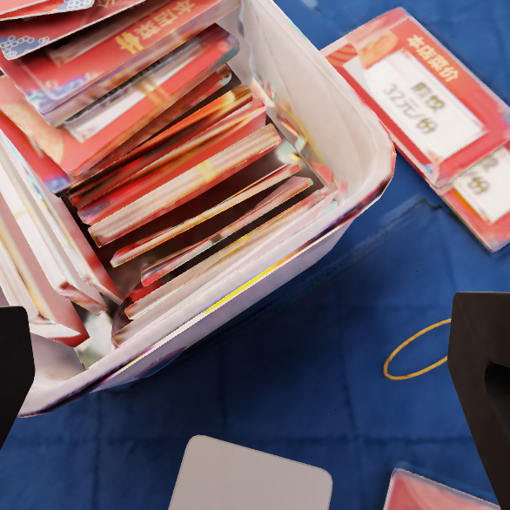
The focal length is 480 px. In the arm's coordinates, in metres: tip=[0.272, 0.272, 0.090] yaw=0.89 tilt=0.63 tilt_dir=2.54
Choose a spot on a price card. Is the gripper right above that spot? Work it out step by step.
Price card: at (434, 81)
Where the gripper would land: (276, 384)
Error right in the picture ≈ 0.082 m
Error up in the picture ≈ 0.147 m
Picture right, in the arm's axes = (cos(yaw), sin(yaw)) = (cos(0.89), sin(0.89)) = (0.629, 0.777)
Picture up, in the arm's axes = (-sin(yaw), cos(yaw)) = (-0.777, 0.629)
Move = error right · picture right + error up · picture up = 0.082 · (0.629, 0.777) + 0.147 · (-0.777, 0.629) = (-0.063, 0.156) m
New position = tip + move = (0.272, 0.272) + (-0.063, 0.156) = (0.209, 0.428) m
Distance to move = √((-0.063)² + 0.156²) = 0.168 m
Lined up (within 0.02 m)? 0.168 ≥ 0.02, so no
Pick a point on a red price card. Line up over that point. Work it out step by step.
Red price card: at (67, 2)
Where the gripper would land: (276, 384)
Error right in the picture ≈ -0.068 m
Error up in the picture ≈ 0.122 m
Picture right, in the arm's axes = (cos(yaw), sin(yaw)) = (cos(0.89), sin(0.89)) = (0.629, 0.777)
Picture up, in the arm's axes = (-sin(yaw), cos(yaw)) = (-0.777, 0.629)
Move = error right · picture right + error up · picture up = -0.068 · (0.629, 0.777) + 0.122 · (-0.777, 0.629) = (-0.138, 0.024) m
New position = tip + move = (0.272, 0.272) + (-0.138, 0.024) = (0.134, 0.296) m
Distance to move = √((-0.138)² + 0.024²) = 0.140 m
Already lined up (within 0.02 m)? 0.140 ≥ 0.02, so no
